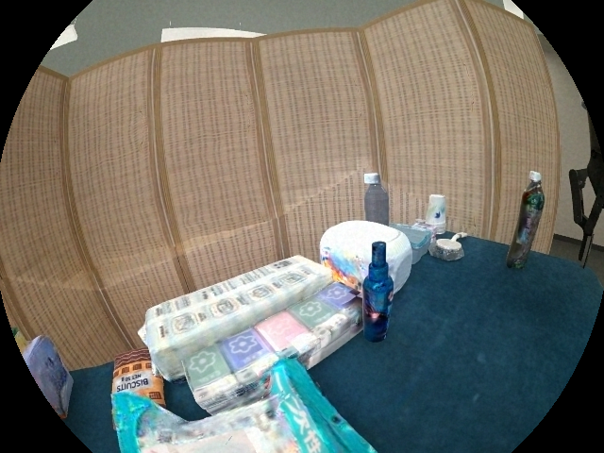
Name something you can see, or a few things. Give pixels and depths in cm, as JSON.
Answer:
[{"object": "white paper cups", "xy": [438, 209], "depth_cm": 58.0}, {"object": "clear water bottle", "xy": [379, 200], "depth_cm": 38.5}, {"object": "white long handled utensil", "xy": [451, 246], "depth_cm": 42.1}, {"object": "small blue bottle", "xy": [377, 292], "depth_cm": 23.2}]

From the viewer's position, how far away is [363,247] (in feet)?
1.00

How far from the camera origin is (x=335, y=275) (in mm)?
367

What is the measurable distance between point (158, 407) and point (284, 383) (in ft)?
0.47

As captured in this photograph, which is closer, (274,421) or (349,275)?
(274,421)

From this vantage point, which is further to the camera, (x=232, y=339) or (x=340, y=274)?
(x=340, y=274)

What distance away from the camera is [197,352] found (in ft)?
0.69

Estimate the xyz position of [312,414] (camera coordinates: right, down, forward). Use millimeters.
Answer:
(9, 164, 134)

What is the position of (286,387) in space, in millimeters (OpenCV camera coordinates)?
(-16, 162, 171)

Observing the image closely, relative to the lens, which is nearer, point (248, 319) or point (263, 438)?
point (263, 438)

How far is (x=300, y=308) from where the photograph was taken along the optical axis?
0.961 ft

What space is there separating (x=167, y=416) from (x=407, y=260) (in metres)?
0.38

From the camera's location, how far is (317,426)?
122mm

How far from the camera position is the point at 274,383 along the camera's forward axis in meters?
0.18

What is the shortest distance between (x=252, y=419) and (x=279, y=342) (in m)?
0.11

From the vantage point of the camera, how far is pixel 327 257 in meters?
0.37

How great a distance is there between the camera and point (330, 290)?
33.0cm

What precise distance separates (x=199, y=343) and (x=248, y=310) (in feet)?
0.26
